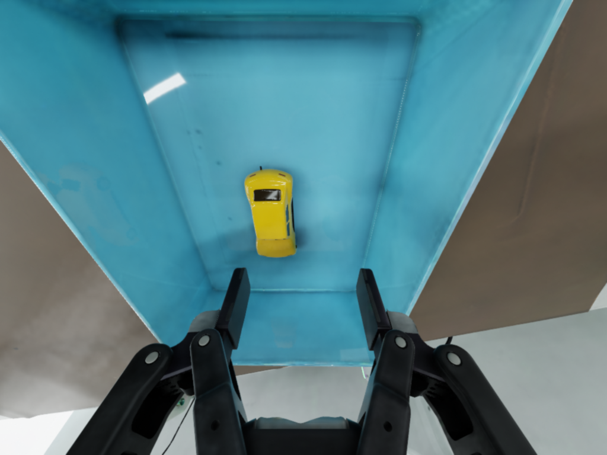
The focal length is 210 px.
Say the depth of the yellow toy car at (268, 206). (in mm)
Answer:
roughly 197 mm
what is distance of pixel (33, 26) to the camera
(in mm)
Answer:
roughly 109 mm
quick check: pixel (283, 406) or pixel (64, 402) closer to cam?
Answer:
pixel (64, 402)
